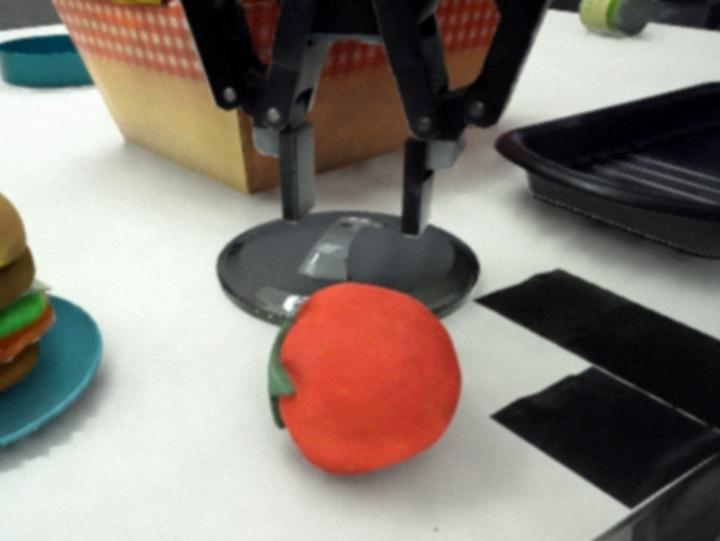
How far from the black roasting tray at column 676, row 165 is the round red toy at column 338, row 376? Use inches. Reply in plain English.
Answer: 13 inches
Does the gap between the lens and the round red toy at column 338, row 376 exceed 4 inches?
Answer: yes
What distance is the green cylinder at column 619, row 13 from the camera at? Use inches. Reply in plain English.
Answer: Its depth is about 33 inches.
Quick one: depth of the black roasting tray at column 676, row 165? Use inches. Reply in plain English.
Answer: The depth is 18 inches.
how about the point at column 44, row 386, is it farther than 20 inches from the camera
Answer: no
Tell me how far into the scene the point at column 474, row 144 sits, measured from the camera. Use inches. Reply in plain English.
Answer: Maybe 20 inches.
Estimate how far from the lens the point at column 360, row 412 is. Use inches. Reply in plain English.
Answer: Roughly 8 inches from the viewpoint.
